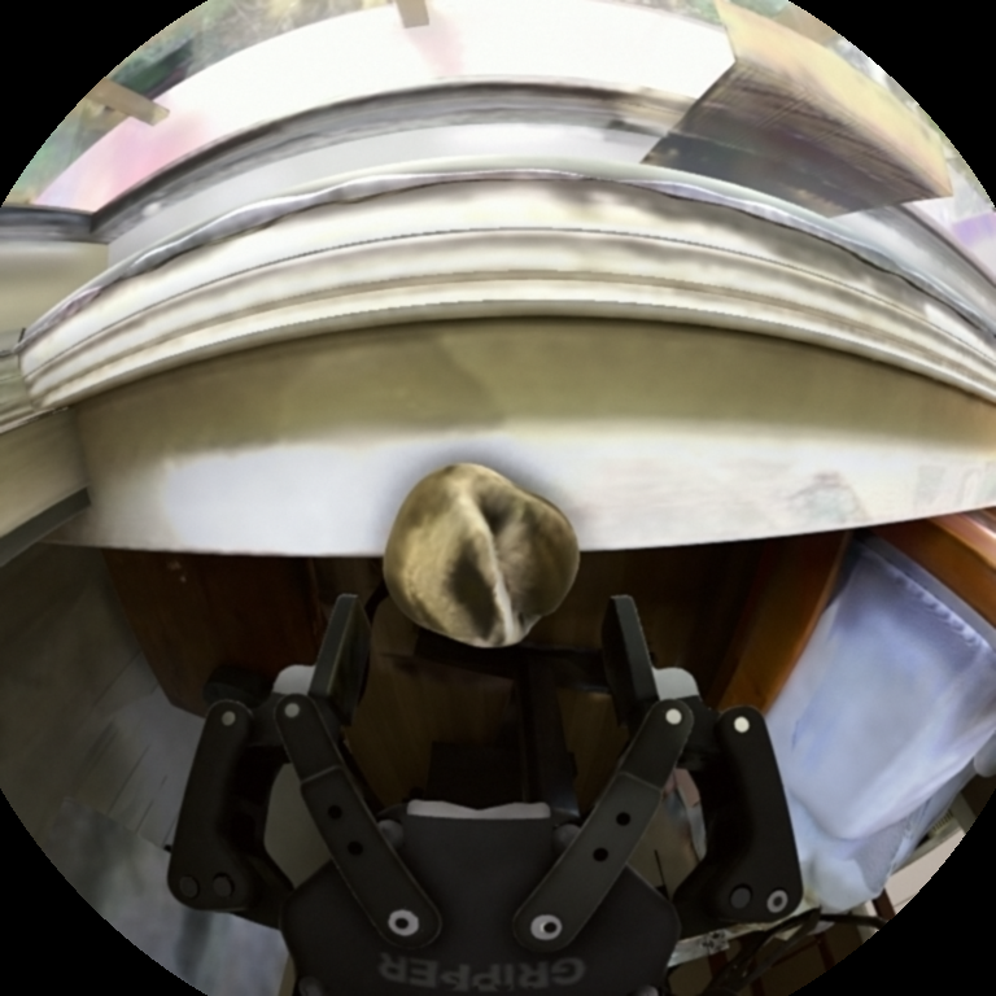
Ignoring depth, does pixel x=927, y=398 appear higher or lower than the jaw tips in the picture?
Higher
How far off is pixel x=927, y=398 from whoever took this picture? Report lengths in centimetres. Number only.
11.7
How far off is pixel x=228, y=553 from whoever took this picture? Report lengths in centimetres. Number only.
14.5
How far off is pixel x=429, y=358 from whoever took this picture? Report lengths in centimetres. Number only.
11.8
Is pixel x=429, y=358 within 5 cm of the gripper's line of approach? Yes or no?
No
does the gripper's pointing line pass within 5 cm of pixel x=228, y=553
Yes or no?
No
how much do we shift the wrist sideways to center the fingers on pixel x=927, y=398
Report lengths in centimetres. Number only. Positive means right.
+23.4
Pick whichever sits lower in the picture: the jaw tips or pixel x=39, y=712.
Pixel x=39, y=712
